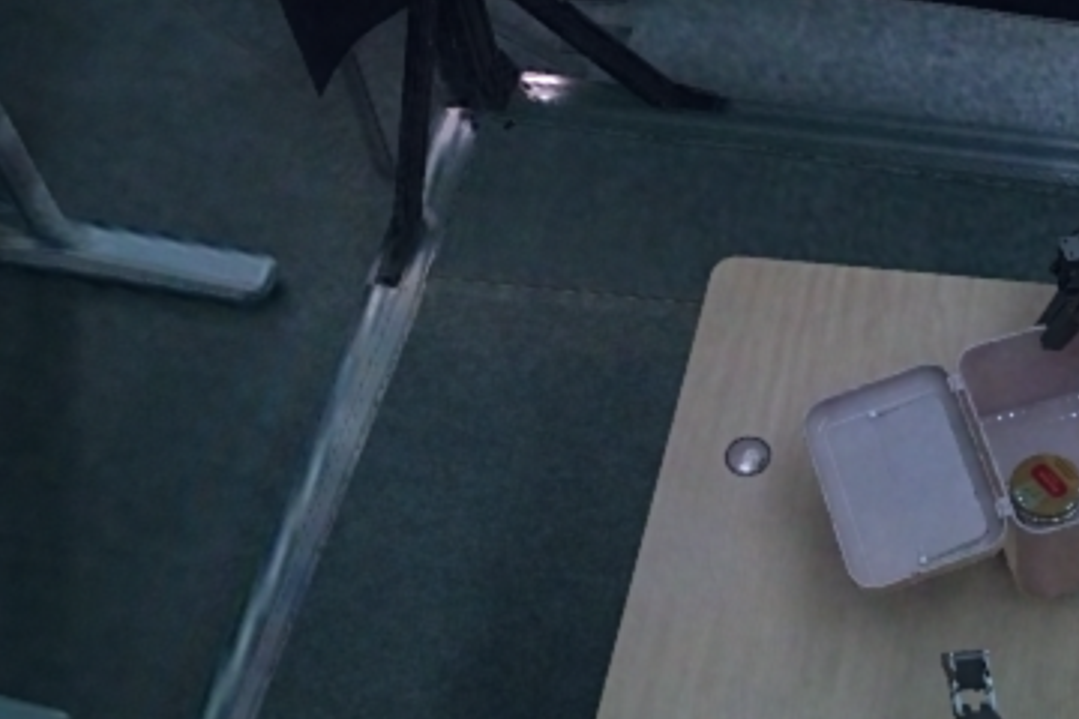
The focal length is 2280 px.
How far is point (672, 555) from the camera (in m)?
2.23
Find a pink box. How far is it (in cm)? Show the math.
Position in the image: (957, 450)
Endpoints: (969, 344), (1039, 598)
Span in the image = √((1039 − 969)² + (598 − 344)²) = 263 px
Actual span ≈ 24.7 cm
Distance = focal length × actual span ÷ span in the image = 2280 × 24.7 ÷ 263 = 214.1 cm
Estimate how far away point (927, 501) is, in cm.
211.5
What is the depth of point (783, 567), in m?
2.20
